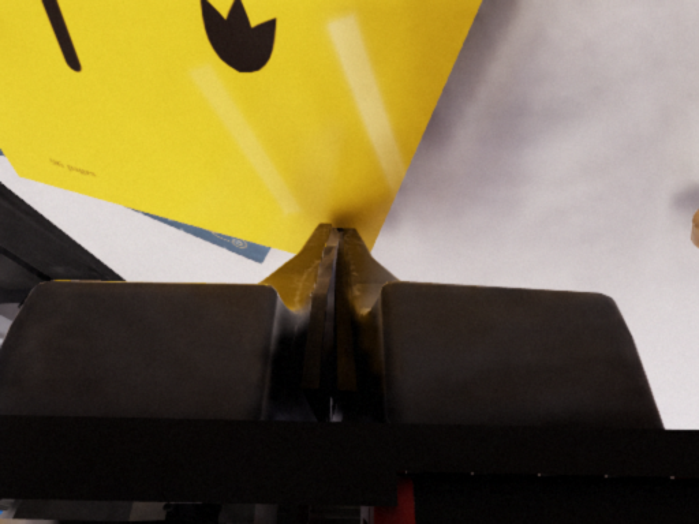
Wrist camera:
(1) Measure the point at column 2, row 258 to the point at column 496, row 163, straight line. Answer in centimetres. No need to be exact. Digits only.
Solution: 34
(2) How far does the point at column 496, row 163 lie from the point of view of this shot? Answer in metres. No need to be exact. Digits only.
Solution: 0.15
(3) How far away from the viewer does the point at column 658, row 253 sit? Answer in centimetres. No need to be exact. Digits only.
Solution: 17
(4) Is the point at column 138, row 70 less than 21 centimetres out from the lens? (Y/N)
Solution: Y
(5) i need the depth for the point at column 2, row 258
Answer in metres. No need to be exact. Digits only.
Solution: 0.29
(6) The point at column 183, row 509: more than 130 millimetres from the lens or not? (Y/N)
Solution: N
